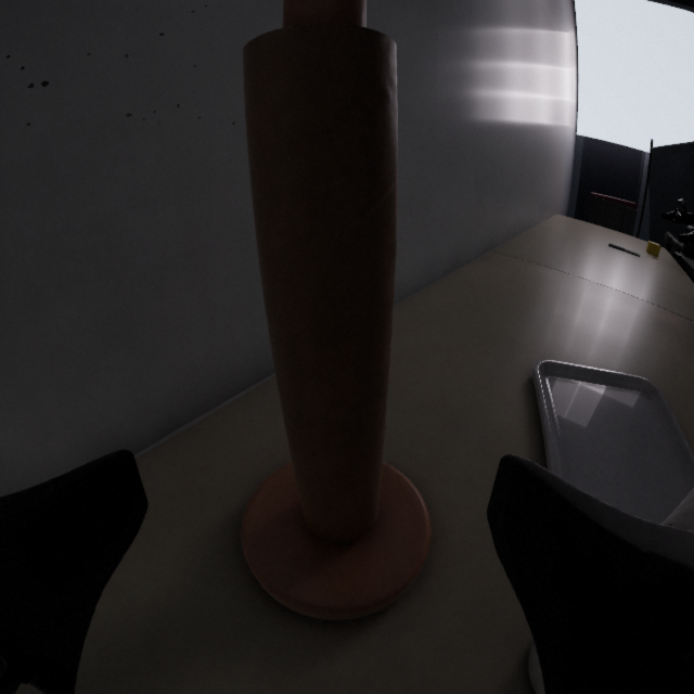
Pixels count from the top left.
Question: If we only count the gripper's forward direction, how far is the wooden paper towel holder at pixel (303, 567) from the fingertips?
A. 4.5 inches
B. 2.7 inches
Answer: B.

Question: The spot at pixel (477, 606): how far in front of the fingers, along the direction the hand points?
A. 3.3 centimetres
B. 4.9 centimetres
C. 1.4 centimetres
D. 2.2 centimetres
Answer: B.

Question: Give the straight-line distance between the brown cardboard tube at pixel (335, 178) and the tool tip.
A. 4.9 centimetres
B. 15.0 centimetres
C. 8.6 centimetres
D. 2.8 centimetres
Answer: C.

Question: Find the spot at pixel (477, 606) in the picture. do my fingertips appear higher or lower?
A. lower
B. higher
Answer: B.

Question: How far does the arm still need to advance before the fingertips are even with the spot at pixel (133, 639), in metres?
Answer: 0.013 metres

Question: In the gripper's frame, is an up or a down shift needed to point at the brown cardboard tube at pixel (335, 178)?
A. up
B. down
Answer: A.

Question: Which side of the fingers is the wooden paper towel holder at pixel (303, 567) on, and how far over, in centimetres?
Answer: left by 1.6 centimetres

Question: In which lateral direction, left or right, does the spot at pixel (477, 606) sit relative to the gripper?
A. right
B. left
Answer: A.

